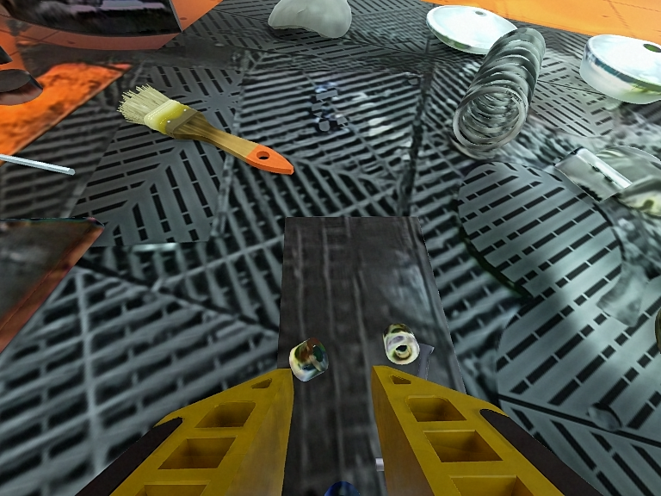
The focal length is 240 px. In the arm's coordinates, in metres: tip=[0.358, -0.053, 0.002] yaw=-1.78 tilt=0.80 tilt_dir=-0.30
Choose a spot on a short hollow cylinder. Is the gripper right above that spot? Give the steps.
Short hollow cylinder: at (311, 364)
Where the gripper would land: (324, 376)
Offset right in the image ≈ -0.007 m
Offset up in the image ≈ 0.006 m
Image right, in the arm's axes = (cos(yaw), sin(yaw)) = (cos(-1.78), sin(-1.78)) = (-0.208, -0.978)
Image up, in the arm's axes = (-sin(yaw), cos(yaw)) = (0.978, -0.208)
Move = offset right × image right + offset up × image up = -0.007 × (-0.208, -0.978) + 0.006 × (0.978, -0.208) = (0.007, 0.006) m
Target = tip + move = (0.358, -0.053) + (0.007, 0.006) = (0.365, -0.047) m
Length of the move = √(0.007² + 0.006²) = 0.009 m
Lined up (within 0.02 m)? 0.009 < 0.02, so yes
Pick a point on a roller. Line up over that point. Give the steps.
Roller: at (392, 335)
Where the gripper would land: (324, 376)
Offset right in the image ≈ 0.037 m
Offset up in the image ≈ 0.019 m
Image right, in the arm's axes = (cos(yaw), sin(yaw)) = (cos(-1.78), sin(-1.78)) = (-0.208, -0.978)
Image up, in the arm's axes = (-sin(yaw), cos(yaw)) = (0.978, -0.208)
Move = offset right × image right + offset up × image up = 0.037 × (-0.208, -0.978) + 0.019 × (0.978, -0.208) = (0.011, -0.040) m
Target = tip + move = (0.358, -0.053) + (0.011, -0.040) = (0.369, -0.093) m
Length of the move = √(0.011² + (-0.040)²) = 0.041 m
Lined up before the move (within 0.02 m)? 0.041 ≥ 0.02, so no
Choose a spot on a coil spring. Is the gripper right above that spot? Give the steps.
Coil spring: at (501, 92)
Where the gripper would land: (324, 376)
Offset right in the image ≈ 0.144 m
Offset up in the image ≈ 0.200 m
Image right, in the arm's axes = (cos(yaw), sin(yaw)) = (cos(-1.78), sin(-1.78)) = (-0.208, -0.978)
Image up, in the arm's axes = (-sin(yaw), cos(yaw)) = (0.978, -0.208)
Move = offset right × image right + offset up × image up = 0.144 × (-0.208, -0.978) + 0.200 × (0.978, -0.208) = (0.166, -0.182) m
Target = tip + move = (0.358, -0.053) + (0.166, -0.182) = (0.524, -0.235) m
Length of the move = √(0.166² + (-0.182)²) = 0.246 m
Lined up (within 0.02 m)? 0.246 ≥ 0.02, so no
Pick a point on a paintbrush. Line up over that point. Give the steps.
Paintbrush: at (176, 122)
Where the gripper would land: (324, 376)
Offset right in the image ≈ -0.131 m
Offset up in the image ≈ 0.202 m
Image right, in the arm's axes = (cos(yaw), sin(yaw)) = (cos(-1.78), sin(-1.78)) = (-0.208, -0.978)
Image up, in the arm's axes = (-sin(yaw), cos(yaw)) = (0.978, -0.208)
Move = offset right × image right + offset up × image up = -0.131 × (-0.208, -0.978) + 0.202 × (0.978, -0.208) = (0.225, 0.086) m
Target = tip + move = (0.358, -0.053) + (0.225, 0.086) = (0.583, 0.033) m
Length of the move = √(0.225² + 0.086²) = 0.241 m
Lined up before the move (within 0.02 m)? 0.241 ≥ 0.02, so no
